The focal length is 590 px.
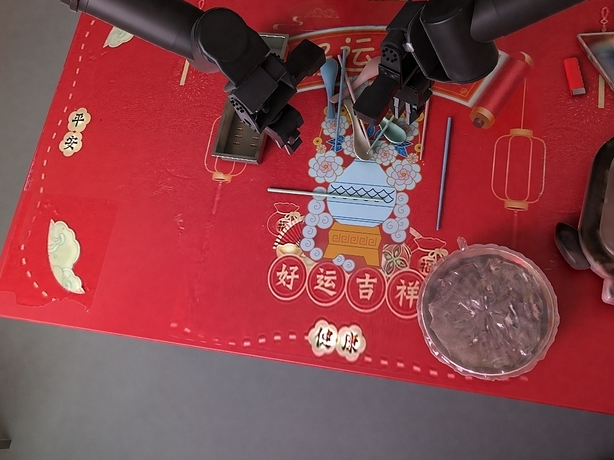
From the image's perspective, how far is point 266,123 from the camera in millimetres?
955

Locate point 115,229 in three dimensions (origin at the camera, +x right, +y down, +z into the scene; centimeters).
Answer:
(-38.9, -0.1, 118.9)

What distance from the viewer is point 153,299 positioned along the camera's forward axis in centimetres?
112.8

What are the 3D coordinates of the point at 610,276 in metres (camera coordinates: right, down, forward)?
(0.488, 0.076, 0.945)

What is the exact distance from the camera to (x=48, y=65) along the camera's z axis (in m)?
2.310

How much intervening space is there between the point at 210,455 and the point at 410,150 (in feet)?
3.740

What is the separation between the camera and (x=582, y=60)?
44.10 inches

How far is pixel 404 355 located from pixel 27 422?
1428mm

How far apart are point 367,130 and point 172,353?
1069mm

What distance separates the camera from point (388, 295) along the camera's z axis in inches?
41.34

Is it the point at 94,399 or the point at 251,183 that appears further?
the point at 94,399

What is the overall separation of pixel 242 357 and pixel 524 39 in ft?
3.919

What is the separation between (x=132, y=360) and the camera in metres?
1.879

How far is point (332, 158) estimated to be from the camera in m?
1.151

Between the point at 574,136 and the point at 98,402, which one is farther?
the point at 98,402

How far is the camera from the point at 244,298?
3.596 ft

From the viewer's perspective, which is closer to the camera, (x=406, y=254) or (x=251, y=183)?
(x=406, y=254)
